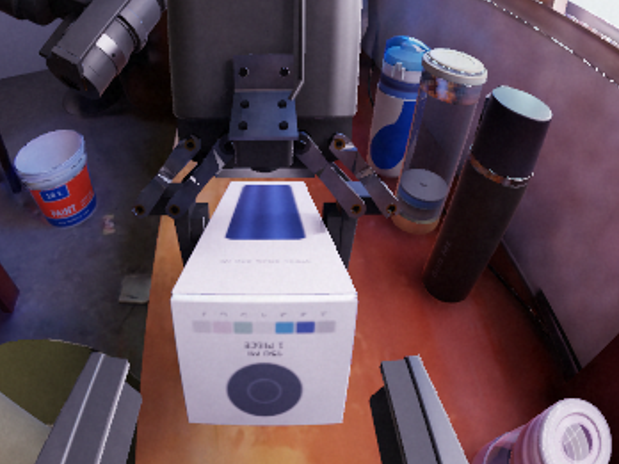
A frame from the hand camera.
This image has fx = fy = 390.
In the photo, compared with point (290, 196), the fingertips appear lower.
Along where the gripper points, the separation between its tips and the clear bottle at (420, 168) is 30.8 centimetres.
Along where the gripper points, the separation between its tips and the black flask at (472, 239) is 19.7 centimetres.
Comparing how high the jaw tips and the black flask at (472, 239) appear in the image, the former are lower.
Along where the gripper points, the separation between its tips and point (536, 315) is 18.5 centimetres.
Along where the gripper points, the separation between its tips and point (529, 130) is 16.5 centimetres.
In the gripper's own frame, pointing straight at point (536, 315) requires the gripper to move down.
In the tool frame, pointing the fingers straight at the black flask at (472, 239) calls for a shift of 19.7 centimetres to the right and 8.3 centimetres down.
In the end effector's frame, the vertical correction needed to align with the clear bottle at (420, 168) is 5.7 centimetres down.
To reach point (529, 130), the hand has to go right.
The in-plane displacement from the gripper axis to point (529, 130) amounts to 20.7 centimetres to the right and 3.4 centimetres up.
